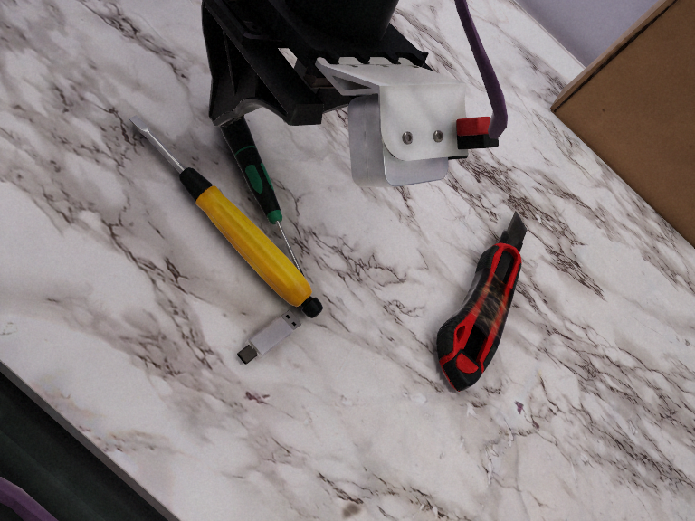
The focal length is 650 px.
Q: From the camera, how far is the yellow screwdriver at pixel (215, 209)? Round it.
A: about 16 inches
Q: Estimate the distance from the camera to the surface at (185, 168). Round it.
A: about 16 inches
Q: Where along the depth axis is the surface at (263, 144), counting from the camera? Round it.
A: about 18 inches
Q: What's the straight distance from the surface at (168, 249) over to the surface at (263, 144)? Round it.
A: about 5 inches
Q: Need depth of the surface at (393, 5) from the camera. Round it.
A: about 13 inches
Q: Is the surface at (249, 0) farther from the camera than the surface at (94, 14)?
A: no
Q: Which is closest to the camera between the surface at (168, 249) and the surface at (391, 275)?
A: the surface at (168, 249)
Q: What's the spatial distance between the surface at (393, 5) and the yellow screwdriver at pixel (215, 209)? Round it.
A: about 6 inches
